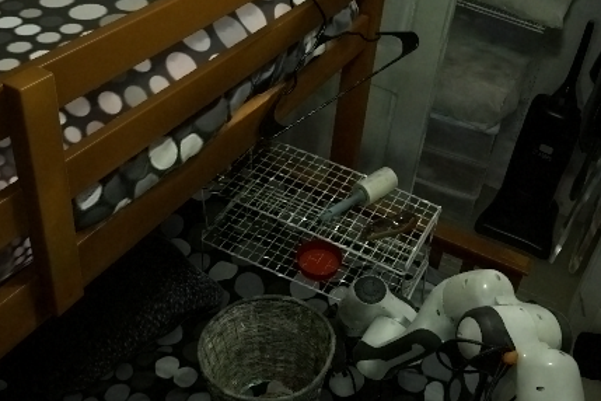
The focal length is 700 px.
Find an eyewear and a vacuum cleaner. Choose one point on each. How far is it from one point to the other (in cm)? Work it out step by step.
Eyewear: pixel (380, 229), depth ≈ 162.0 cm
Vacuum cleaner: pixel (542, 146), depth ≈ 325.1 cm
Offset across the image ≈ 74.3 cm
Depth offset = 325.1 - 162.0 = 163.1 cm
Total distance = √(offset across the image² + depth offset²) = √(74.3² + 163.1²) = 179.2 cm
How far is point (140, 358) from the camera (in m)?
1.657
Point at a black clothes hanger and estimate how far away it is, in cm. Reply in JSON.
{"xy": [409, 39], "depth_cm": 151.8}
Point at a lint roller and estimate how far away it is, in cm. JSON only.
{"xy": [369, 192], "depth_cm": 167.3}
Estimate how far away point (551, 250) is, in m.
3.416
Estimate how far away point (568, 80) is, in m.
3.151
